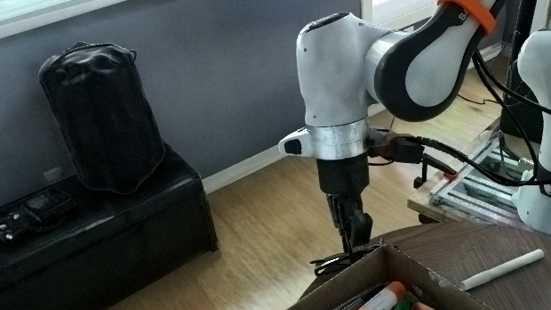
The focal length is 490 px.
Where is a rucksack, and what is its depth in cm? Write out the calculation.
Location: (107, 139)
Opposite edges: (77, 42), (136, 187)
Apparent size = √((136 − 77)² + (187 − 42)²) = 157 px
Actual size ≈ 55.1 cm
Depth = focal length × actual size ÷ apparent size = 490 × 55.1 ÷ 157 = 172.0 cm
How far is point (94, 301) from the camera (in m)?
1.985
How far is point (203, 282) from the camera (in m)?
2.114
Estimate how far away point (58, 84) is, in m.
1.651
